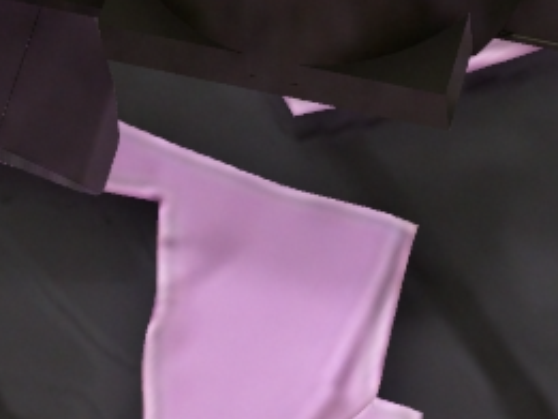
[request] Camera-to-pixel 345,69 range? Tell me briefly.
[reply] The depth is 56.6 cm.
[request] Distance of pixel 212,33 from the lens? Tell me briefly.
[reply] 56.8 cm, roughly.
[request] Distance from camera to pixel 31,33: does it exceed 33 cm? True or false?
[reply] True.
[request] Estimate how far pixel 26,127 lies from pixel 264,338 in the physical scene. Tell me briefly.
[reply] Around 13.4 cm, point to point.
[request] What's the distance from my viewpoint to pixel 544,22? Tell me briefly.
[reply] Maybe 58.8 cm.
